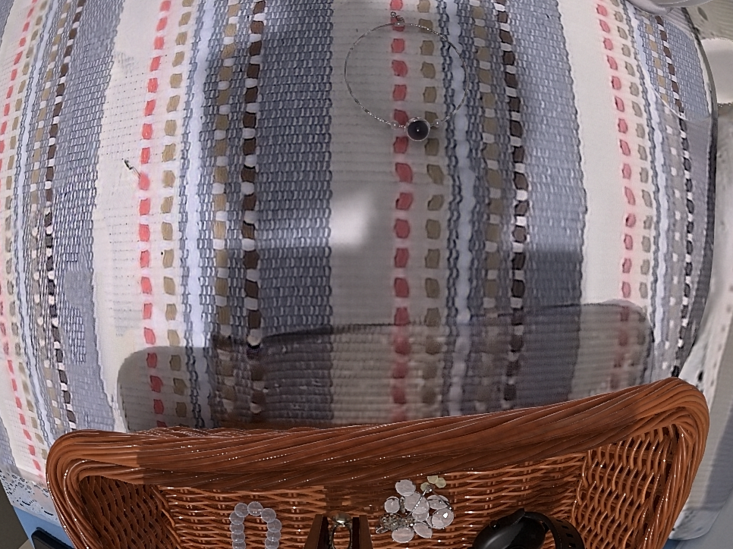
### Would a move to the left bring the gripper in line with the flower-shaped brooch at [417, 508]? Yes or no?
no

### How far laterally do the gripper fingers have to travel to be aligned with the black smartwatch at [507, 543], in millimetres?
About 89 millimetres to the right, I think.

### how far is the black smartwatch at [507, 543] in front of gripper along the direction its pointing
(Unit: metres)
Approximately 0.014 metres.

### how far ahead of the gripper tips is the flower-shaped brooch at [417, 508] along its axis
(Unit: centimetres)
1.0 centimetres forward.

